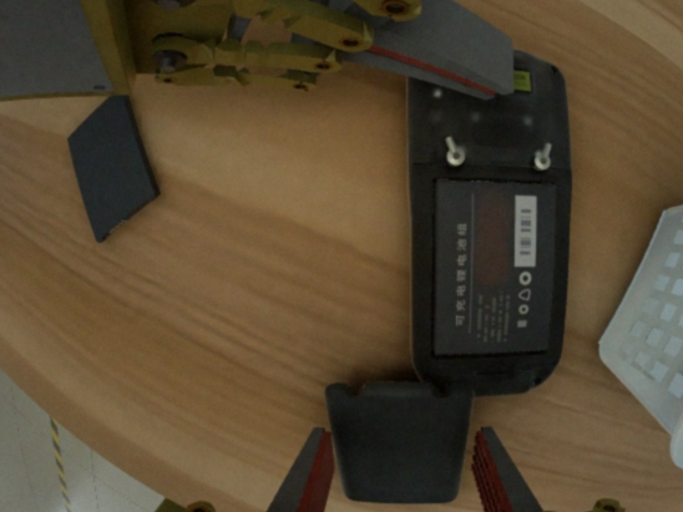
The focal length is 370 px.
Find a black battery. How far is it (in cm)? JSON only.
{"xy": [479, 229], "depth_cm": 14.6}
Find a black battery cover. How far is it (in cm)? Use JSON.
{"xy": [390, 441], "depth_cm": 15.5}
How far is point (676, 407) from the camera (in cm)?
9.7
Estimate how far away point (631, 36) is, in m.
0.150
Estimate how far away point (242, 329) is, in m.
0.170
